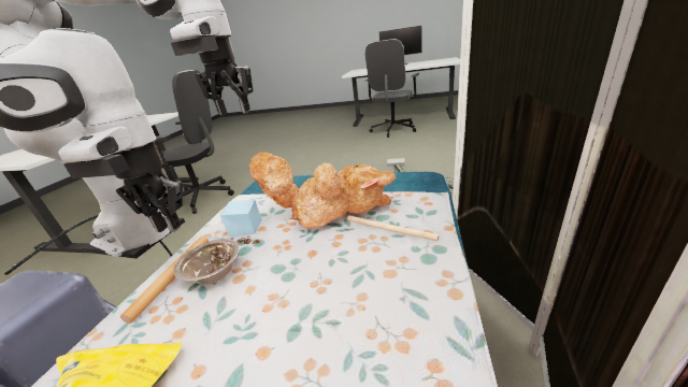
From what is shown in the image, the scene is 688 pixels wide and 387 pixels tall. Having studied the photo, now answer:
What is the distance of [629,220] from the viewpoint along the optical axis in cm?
54.1

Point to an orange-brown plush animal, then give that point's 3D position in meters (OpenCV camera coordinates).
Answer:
[323,195], at (-0.050, 0.004, 0.683)

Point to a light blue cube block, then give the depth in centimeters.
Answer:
(240, 216), 74.1 centimeters

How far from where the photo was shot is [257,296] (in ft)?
1.863

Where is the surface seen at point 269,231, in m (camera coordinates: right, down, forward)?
(-0.199, 0.102, 0.769)

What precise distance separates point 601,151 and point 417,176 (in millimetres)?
462

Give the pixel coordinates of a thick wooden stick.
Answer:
[129,315]

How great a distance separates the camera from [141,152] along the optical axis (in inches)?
19.18

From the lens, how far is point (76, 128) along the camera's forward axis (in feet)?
2.067

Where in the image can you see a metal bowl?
(187,270)

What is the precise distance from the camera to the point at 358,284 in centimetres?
56.2

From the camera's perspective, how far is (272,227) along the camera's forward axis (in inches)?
30.94

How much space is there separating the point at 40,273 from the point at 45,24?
61.1 cm

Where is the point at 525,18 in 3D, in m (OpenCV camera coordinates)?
(0.514, -0.496, 0.818)

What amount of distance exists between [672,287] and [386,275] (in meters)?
0.406

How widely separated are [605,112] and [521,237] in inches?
19.57

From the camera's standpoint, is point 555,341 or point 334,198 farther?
point 555,341

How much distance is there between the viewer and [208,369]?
447 mm

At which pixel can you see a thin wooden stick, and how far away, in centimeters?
[417,233], 66.2 centimeters

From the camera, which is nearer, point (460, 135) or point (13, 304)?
point (13, 304)

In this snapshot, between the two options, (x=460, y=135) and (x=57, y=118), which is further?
(x=460, y=135)

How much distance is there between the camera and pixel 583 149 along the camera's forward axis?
744 millimetres
